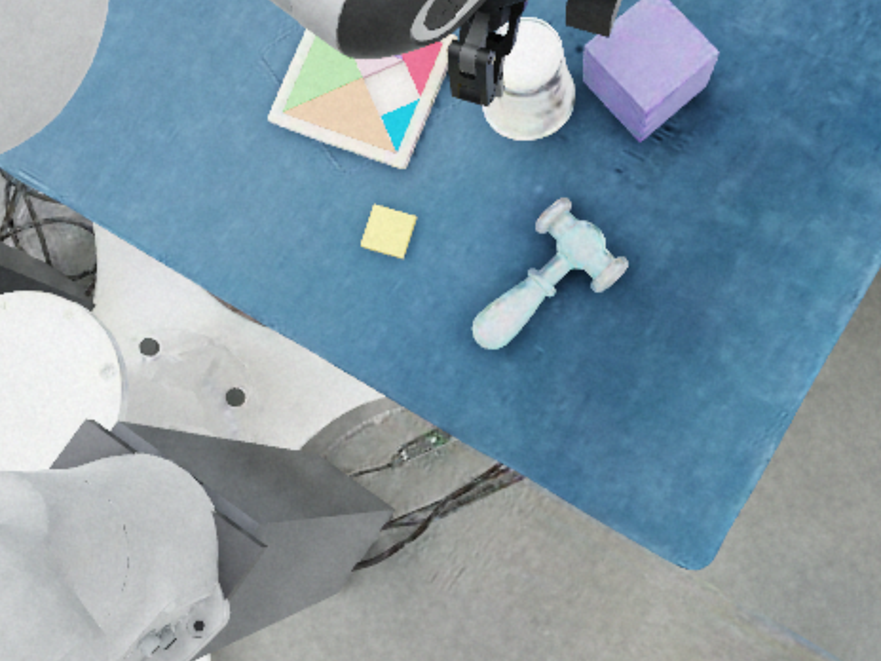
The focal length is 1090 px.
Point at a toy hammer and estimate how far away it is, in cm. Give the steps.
Position in the image: (494, 318)
Edge pixels: (481, 345), (598, 228)
Size in pixels = √((598 − 481)² + (345 − 228)²) = 165 px
Real size ≈ 12.6 cm
Depth = focal length × real size ÷ size in pixels = 1090 × 12.6 ÷ 165 = 83.2 cm
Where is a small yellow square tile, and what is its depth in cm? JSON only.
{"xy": [386, 225], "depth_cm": 86.7}
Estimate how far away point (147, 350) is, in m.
1.493
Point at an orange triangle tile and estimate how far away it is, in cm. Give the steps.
Position in the image: (335, 111)
Edge pixels: (339, 132), (359, 77)
Size in pixels = √((359 − 339)² + (132 − 77)²) = 59 px
Real size ≈ 4.9 cm
Depth = focal length × real size ÷ size in pixels = 1090 × 4.9 ÷ 59 = 90.5 cm
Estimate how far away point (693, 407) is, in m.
0.836
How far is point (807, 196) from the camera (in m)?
0.864
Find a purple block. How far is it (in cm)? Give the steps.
Position in the image: (652, 57)
Edge pixels: (604, 104), (690, 24)
Size in pixels = √((690 − 604)² + (104 − 24)²) = 117 px
Real size ≈ 9.5 cm
Depth = focal length × real size ÷ size in pixels = 1090 × 9.5 ÷ 117 = 88.5 cm
